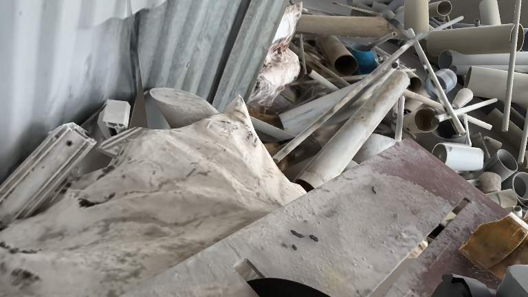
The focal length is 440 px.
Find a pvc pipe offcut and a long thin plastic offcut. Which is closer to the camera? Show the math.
Pvc pipe offcut: pixel (429, 123), depth ≈ 165.0 cm
Long thin plastic offcut: pixel (315, 125), depth ≈ 144.9 cm
Depths: 144.9 < 165.0
Closer: long thin plastic offcut
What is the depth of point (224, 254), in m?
0.513
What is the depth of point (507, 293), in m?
0.197
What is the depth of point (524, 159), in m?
1.905
